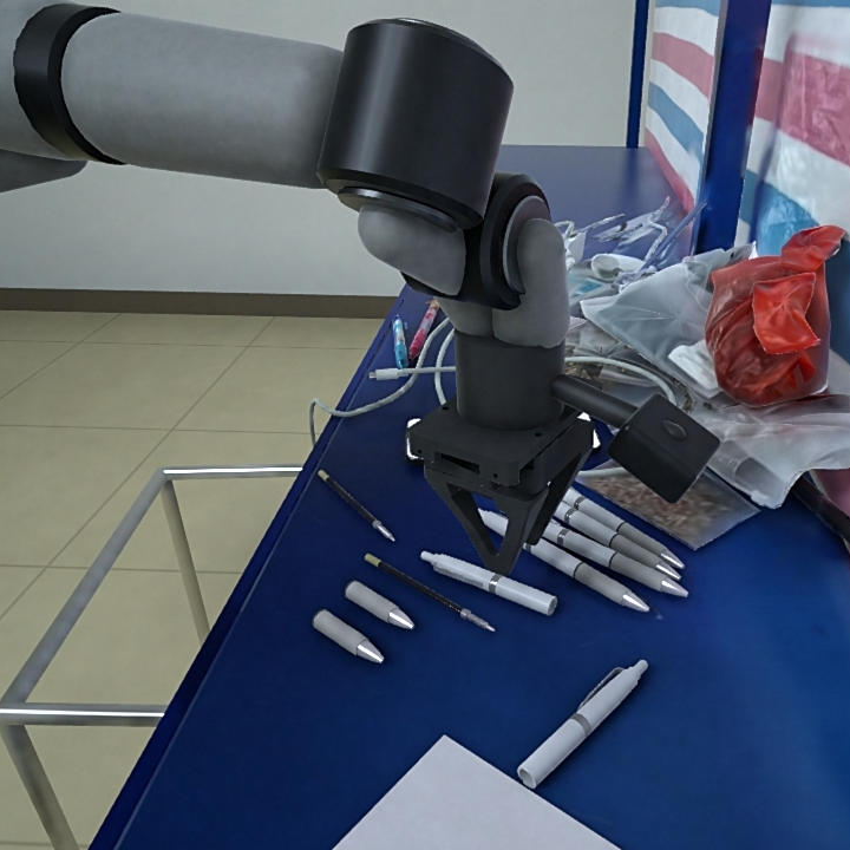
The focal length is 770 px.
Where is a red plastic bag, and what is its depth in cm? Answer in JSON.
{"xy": [785, 312], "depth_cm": 54.7}
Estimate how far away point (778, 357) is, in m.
0.580
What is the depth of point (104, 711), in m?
0.780
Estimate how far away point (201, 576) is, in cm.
160.9
